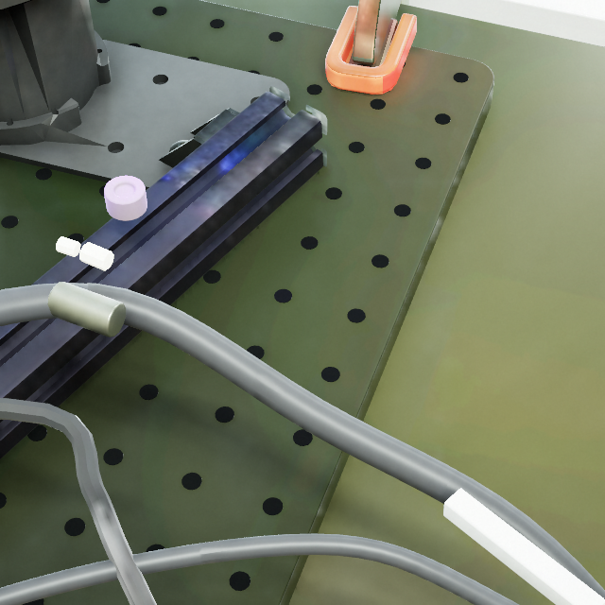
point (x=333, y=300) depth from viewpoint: 42.0 centimetres
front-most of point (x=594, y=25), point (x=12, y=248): point (x=12, y=248)
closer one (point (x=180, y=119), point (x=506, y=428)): point (x=506, y=428)
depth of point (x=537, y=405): 40.8 centimetres
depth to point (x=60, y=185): 45.6 centimetres
